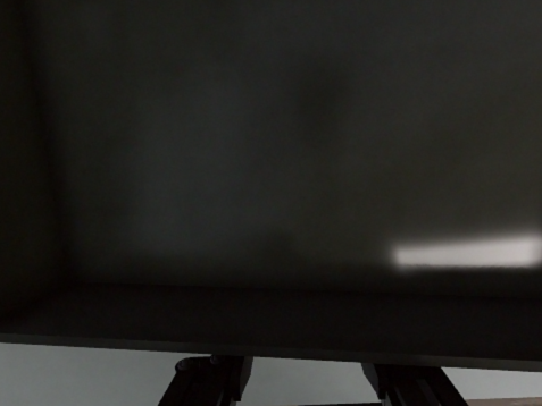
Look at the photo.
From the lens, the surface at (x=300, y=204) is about 12 centimetres away.
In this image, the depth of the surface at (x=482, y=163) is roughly 11 centimetres.
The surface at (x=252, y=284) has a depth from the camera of 13 centimetres.
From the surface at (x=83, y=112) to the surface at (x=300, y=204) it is 9 centimetres.
